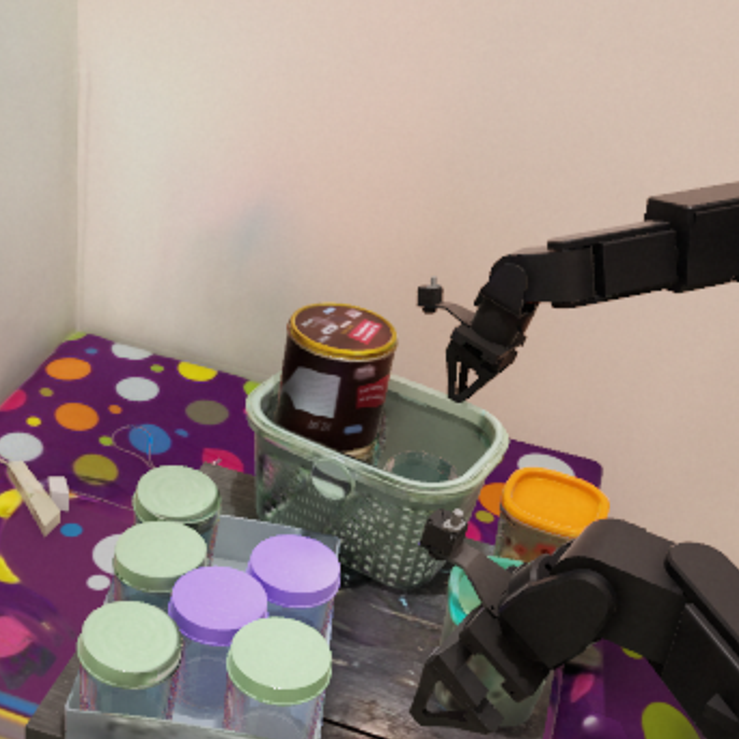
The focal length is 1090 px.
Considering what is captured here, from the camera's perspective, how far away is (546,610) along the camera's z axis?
2.397 ft

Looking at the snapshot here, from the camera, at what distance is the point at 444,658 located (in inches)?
29.51

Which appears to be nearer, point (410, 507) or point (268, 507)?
point (410, 507)

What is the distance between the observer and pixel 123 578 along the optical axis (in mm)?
1067

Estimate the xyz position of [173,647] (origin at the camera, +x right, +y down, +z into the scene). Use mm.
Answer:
(-181, 256, 979)

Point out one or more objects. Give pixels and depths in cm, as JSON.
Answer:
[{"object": "purple lid", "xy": [205, 619], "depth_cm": 100.7}, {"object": "green lid", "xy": [281, 656], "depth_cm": 97.5}, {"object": "clear jar", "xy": [238, 712], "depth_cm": 97.1}]

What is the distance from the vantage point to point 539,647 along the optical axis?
0.744 metres

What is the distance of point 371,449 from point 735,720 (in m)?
0.717

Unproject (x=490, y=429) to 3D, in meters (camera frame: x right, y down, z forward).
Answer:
(0.145, 0.074, 1.320)

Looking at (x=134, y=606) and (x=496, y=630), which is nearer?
(x=496, y=630)

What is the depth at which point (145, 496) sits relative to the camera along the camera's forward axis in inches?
45.61

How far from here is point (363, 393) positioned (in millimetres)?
1246

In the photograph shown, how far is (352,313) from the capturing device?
4.282ft

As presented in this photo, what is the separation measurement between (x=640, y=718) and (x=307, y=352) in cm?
101.7

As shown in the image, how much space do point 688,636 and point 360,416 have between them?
63.8cm

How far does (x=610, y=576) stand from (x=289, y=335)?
0.618 metres

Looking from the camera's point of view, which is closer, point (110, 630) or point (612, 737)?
point (110, 630)

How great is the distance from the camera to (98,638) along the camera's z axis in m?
0.963
